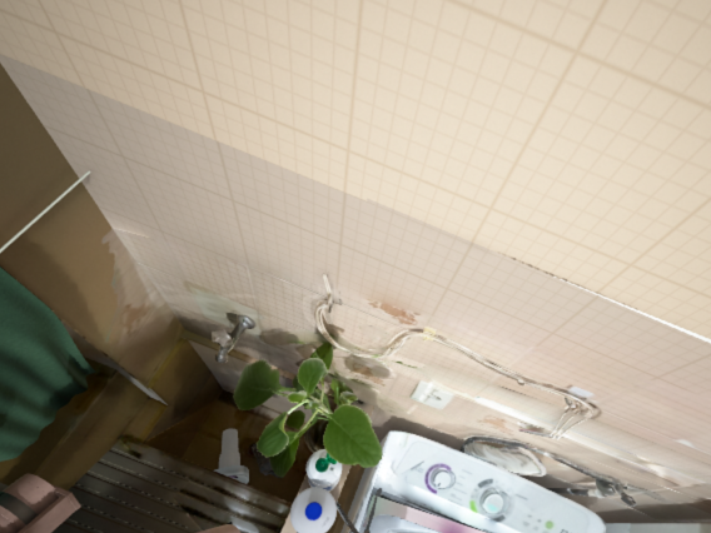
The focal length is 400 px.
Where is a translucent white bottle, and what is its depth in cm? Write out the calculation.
Location: (306, 526)
Endpoints: (290, 512), (336, 512)
Span in pixels = 336 - 290 = 46 px
True span ≈ 8.7 cm
Distance from the camera = focal length * true span / span in pixels = 400 * 8.7 / 46 = 75.7 cm
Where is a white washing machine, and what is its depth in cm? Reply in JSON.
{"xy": [412, 462], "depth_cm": 105.2}
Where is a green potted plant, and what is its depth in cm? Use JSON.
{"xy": [344, 434], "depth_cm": 66.8}
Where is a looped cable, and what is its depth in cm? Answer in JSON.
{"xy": [571, 397], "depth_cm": 67.9}
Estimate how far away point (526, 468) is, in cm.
95.9
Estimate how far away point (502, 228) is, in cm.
44.2
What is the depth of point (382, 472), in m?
1.039
